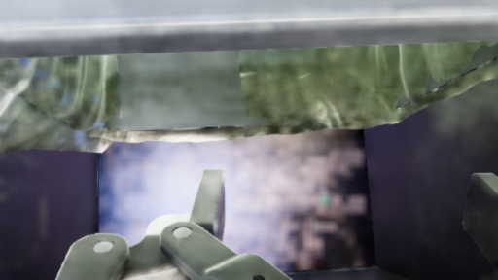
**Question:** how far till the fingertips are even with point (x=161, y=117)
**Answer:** 31.9cm forward.

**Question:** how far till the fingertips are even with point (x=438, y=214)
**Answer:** 27.3cm forward.

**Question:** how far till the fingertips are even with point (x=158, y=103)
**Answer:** 32.5cm forward.

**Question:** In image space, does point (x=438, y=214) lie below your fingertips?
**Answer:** Yes.

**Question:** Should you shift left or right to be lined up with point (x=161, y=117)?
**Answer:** Pretty sure it's left.

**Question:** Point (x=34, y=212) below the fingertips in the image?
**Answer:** Yes.

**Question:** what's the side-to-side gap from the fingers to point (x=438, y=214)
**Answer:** Probably 16.5cm to the right.

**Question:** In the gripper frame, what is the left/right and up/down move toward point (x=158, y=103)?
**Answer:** In the end effector's frame, pointing the fingers straight at point (x=158, y=103) calls for a shift of 14.0cm to the left and 7.2cm down.

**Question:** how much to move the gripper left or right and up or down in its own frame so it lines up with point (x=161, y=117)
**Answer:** The gripper should go 13.5cm to the left and 8.6cm down.

